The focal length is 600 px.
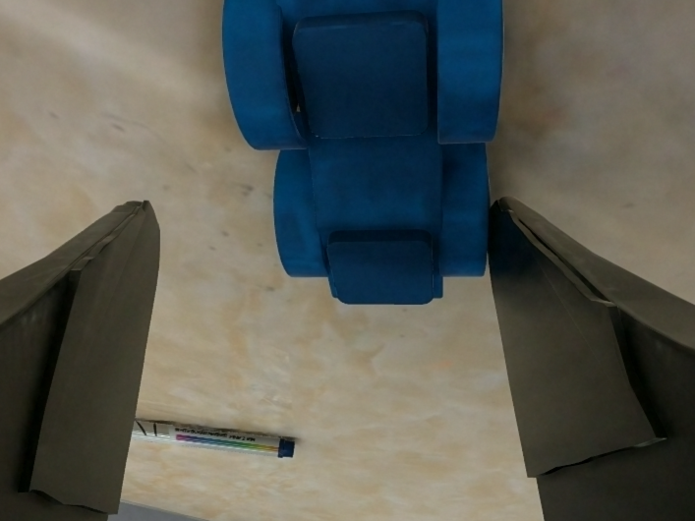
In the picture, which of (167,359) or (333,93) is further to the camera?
(167,359)

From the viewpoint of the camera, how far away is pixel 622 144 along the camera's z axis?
16.1 cm

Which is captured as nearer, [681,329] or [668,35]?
[681,329]

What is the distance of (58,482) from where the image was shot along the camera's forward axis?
9.8 centimetres

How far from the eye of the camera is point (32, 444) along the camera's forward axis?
9.1 centimetres

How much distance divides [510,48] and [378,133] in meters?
0.041

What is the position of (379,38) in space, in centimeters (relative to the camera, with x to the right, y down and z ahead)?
(0.6, -4.3, 11.5)

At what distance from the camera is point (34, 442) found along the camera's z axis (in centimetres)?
9.2

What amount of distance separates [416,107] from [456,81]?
0.045 feet

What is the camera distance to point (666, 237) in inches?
7.36

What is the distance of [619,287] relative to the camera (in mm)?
97

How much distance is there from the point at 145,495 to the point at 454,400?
0.889 feet

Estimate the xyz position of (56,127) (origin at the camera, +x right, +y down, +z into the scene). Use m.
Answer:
(-0.085, -0.039, 0.175)

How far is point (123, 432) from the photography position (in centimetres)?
12.7

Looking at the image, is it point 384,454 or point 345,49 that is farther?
point 384,454

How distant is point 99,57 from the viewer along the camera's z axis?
156 mm

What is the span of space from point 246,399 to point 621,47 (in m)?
0.231

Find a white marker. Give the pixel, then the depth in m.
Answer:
[276,446], 0.326 m
